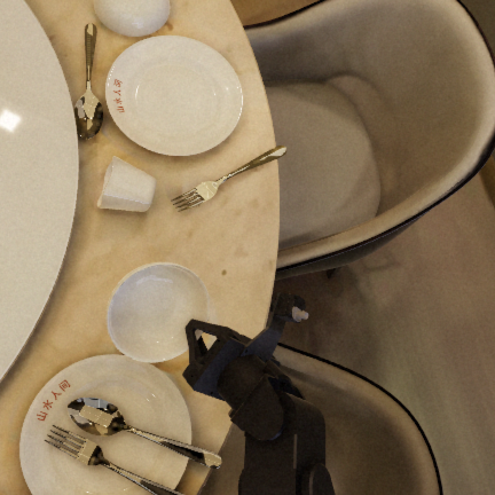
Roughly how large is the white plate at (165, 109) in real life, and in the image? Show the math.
Actual size ≈ 20.3 cm
Edge pixels: (105, 95), (242, 95)
Size in the image = 242 − 105 = 137 px
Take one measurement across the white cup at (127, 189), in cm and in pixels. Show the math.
Actual size ≈ 5.9 cm
Edge pixels: (122, 209), (134, 167)
Size in the image = √((134 − 122)² + (209 − 167)²) = 44 px
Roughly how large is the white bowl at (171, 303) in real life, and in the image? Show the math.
Actual size ≈ 11.9 cm
Edge pixels: (126, 356), (186, 267)
Size in the image = √((186 − 126)² + (356 − 267)²) = 107 px
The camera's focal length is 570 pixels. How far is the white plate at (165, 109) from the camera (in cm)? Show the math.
Depth = focal length × actual size ÷ size in the image = 570 × 20.3 ÷ 137 = 84.5 cm
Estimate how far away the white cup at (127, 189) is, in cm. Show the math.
Depth = focal length × actual size ÷ size in the image = 570 × 5.9 ÷ 44 = 76.4 cm
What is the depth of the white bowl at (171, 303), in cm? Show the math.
Depth = focal length × actual size ÷ size in the image = 570 × 11.9 ÷ 107 = 63.4 cm
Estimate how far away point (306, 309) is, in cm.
161.4
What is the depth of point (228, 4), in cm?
94.0
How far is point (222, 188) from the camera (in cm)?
84.3
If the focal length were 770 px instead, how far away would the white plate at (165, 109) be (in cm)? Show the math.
Depth = focal length × actual size ÷ size in the image = 770 × 20.3 ÷ 137 = 114.1 cm
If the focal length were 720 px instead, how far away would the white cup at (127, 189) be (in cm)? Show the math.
Depth = focal length × actual size ÷ size in the image = 720 × 5.9 ÷ 44 = 96.5 cm
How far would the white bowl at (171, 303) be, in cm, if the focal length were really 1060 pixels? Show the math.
Depth = focal length × actual size ÷ size in the image = 1060 × 11.9 ÷ 107 = 117.9 cm
